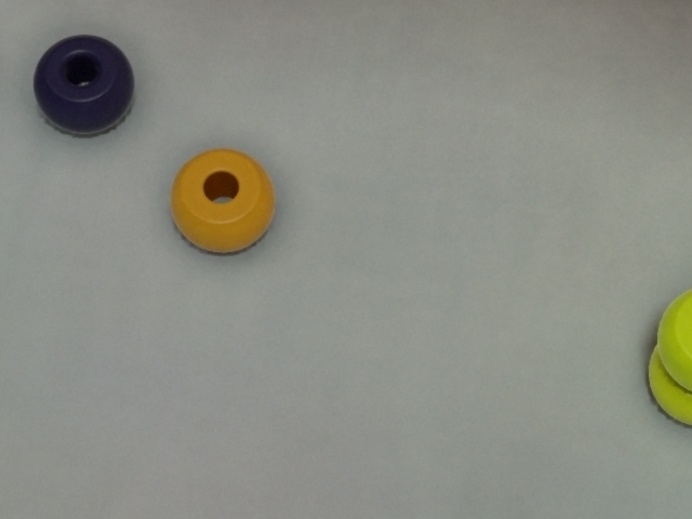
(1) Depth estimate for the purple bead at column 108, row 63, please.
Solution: The distance between the lens and the purple bead at column 108, row 63 is 68.4 cm.
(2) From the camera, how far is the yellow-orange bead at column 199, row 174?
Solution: Relative to the camera, the yellow-orange bead at column 199, row 174 sits at a depth of 66.8 cm.
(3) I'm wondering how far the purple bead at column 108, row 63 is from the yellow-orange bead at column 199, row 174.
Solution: From the yellow-orange bead at column 199, row 174 to the purple bead at column 108, row 63 it is 4.7 cm.
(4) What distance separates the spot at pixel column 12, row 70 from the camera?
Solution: The photo places the spot at pixel column 12, row 70 at a depth of 70.4 cm.
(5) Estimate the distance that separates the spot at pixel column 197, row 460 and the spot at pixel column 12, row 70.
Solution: The 3D distance between the spot at pixel column 197, row 460 and the spot at pixel column 12, row 70 comes to 14.2 cm.
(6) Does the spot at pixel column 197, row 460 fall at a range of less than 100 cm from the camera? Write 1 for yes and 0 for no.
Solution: 1
